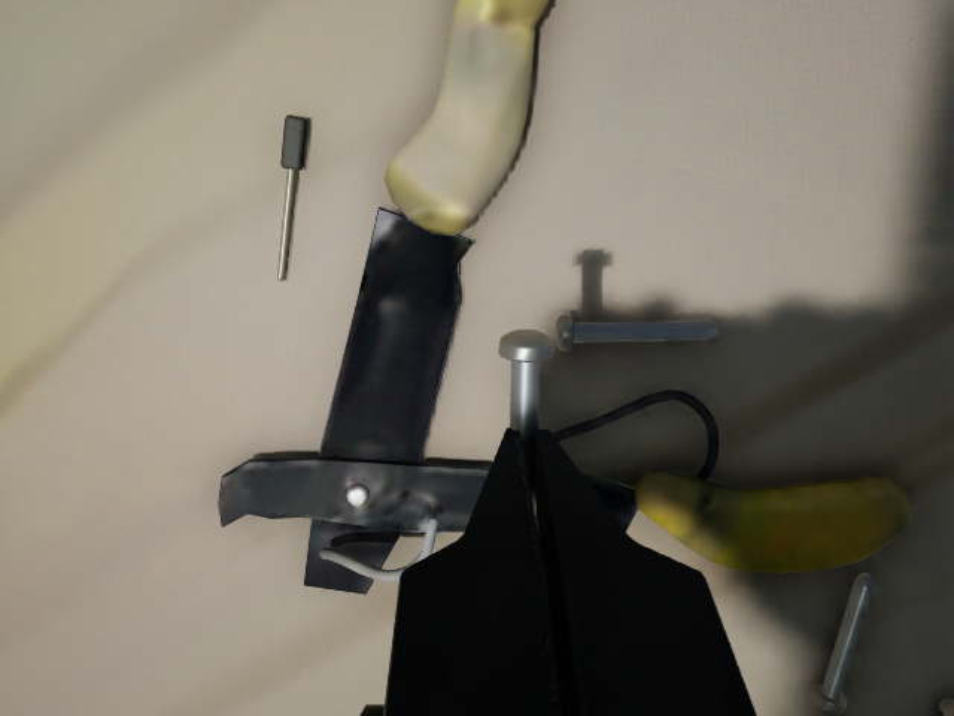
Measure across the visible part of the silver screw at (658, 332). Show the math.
True span ≈ 3.2 cm
Opposite edges: (554, 332), (718, 332)
Apparent span = 718 - 554 = 164 px
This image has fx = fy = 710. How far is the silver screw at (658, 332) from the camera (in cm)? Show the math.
Depth = focal length × true span / apparent span = 710 × 3.2 / 164 = 13.9 cm
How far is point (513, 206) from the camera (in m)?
0.136
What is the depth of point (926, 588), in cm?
15.6
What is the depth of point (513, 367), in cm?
9.0
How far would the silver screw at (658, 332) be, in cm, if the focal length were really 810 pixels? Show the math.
Depth = focal length × true span / apparent span = 810 × 3.2 / 164 = 15.8 cm
